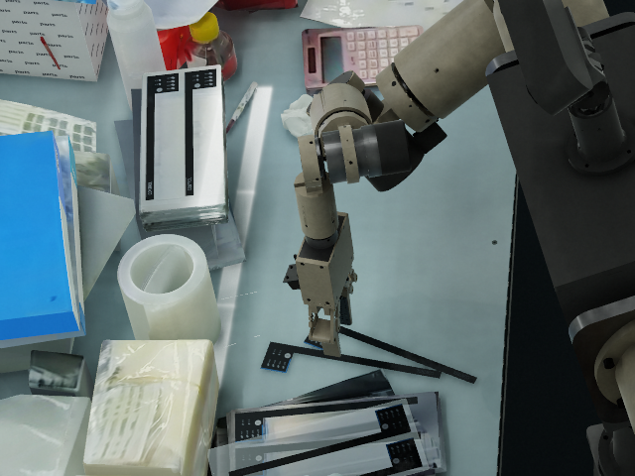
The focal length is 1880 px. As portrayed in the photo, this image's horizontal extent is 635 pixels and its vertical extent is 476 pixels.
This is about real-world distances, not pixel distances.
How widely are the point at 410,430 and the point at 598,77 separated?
682 mm

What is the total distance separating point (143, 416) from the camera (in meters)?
2.183

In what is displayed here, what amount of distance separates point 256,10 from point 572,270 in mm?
1117

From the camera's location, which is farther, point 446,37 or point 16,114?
point 16,114

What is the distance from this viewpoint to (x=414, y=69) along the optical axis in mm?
2231

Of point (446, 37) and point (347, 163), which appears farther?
point (446, 37)

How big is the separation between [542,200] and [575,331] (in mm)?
142

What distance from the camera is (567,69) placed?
1626 millimetres

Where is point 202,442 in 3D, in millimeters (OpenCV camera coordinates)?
(-135, 242, 2220)

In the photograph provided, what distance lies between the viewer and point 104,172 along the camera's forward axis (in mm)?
2464

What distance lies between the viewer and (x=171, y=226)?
7.812ft

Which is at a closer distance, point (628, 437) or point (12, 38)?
point (628, 437)

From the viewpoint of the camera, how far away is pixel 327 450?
2.231m

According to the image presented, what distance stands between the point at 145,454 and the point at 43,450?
131 millimetres

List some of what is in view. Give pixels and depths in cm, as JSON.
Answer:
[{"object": "black panel", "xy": [277, 354], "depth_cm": 235.0}, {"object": "white film roll", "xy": [180, 267], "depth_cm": 235.5}]

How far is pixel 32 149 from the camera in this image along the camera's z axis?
92.51 inches

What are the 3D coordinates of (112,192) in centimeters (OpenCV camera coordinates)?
(-26.9, -5.9, 246.8)

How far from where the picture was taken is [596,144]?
5.834 feet
